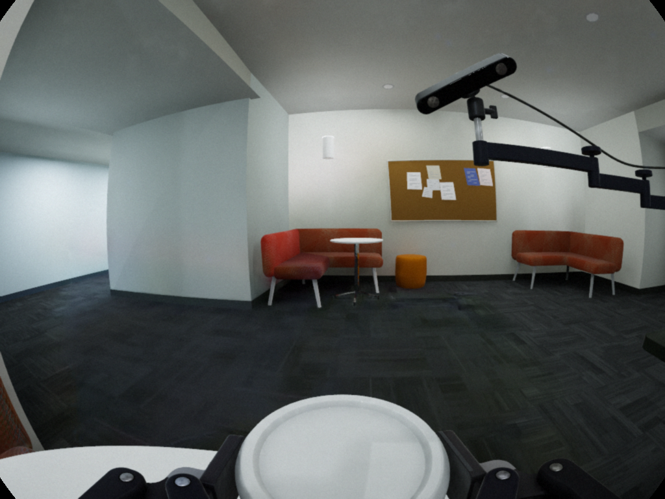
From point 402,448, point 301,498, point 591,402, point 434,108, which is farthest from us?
point 591,402

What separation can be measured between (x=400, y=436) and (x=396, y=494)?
30mm

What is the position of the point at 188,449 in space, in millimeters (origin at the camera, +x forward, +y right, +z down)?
(200, -144, 199)

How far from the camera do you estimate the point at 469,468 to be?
6.4 cm

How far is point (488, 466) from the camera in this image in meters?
0.07

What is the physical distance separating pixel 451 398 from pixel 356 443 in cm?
151.8

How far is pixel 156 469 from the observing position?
0.16 metres

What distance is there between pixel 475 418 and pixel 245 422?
1128mm

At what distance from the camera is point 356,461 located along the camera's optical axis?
8.3cm

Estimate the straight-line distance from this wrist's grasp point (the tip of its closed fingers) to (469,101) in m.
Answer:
0.45

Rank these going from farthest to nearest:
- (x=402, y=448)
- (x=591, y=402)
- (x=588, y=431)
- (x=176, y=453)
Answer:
(x=591, y=402) > (x=588, y=431) > (x=176, y=453) > (x=402, y=448)

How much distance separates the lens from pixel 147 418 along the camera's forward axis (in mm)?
1012

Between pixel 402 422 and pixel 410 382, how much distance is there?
5.266 ft

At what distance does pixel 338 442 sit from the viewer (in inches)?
3.70

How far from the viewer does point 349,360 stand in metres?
1.79

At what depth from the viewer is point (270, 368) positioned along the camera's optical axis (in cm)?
167.9

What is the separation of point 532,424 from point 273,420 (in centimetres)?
148.5

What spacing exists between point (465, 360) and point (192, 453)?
73.79 inches

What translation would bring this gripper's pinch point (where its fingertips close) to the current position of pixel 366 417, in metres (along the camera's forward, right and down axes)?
(0.001, 0.012, -0.015)

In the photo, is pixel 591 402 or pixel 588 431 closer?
pixel 588 431

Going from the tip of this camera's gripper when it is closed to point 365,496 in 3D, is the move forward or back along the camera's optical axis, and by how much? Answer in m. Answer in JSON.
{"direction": "back", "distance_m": 0.042}

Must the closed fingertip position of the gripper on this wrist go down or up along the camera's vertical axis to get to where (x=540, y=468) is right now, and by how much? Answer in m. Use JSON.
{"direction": "up", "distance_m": 0.021}

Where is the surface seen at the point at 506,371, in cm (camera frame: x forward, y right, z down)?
(141.6, 111.6, 78.4)

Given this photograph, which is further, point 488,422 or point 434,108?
point 488,422

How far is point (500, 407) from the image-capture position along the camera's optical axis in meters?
1.10

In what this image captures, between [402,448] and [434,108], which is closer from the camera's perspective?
[402,448]

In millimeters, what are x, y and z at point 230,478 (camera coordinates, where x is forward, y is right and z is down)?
(72, -37, 84)
